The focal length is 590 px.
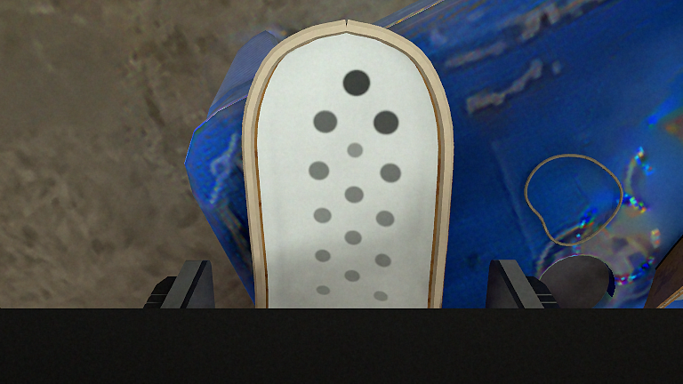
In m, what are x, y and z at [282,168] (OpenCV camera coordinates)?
(-0.018, -0.007, 0.181)

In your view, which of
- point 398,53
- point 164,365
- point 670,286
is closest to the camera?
point 164,365

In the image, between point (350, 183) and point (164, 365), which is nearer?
point (164, 365)

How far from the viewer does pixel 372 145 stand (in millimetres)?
179

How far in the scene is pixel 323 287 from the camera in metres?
0.207

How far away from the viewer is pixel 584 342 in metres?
0.026

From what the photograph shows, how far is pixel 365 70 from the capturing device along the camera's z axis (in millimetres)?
168

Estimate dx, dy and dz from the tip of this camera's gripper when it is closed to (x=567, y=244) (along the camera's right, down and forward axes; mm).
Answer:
(89, -6, 49)

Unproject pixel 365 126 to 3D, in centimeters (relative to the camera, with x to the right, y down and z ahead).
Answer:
(0.7, -1.9, 17.6)

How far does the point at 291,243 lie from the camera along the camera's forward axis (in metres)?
0.195

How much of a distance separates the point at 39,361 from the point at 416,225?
0.166 m

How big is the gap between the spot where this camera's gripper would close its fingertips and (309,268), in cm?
1.8

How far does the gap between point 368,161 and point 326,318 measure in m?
0.154

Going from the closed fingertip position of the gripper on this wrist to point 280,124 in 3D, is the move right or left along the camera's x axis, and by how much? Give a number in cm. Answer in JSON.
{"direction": "left", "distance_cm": 2.1}

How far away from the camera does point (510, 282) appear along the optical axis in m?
0.164

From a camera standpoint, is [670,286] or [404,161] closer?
[404,161]

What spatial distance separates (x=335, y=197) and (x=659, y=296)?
0.138 metres

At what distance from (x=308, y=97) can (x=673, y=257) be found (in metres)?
0.165

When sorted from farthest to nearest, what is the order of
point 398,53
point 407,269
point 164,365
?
point 407,269
point 398,53
point 164,365

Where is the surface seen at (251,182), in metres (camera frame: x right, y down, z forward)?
(-0.027, -0.003, 0.178)

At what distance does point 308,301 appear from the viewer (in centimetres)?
21.3

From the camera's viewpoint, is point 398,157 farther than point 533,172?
No

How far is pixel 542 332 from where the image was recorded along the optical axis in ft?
0.088

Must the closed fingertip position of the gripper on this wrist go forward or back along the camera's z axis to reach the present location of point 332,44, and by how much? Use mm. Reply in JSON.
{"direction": "back", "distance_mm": 26}

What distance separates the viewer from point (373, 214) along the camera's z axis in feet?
0.619

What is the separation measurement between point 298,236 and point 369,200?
0.088 ft

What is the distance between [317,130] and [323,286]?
60 mm
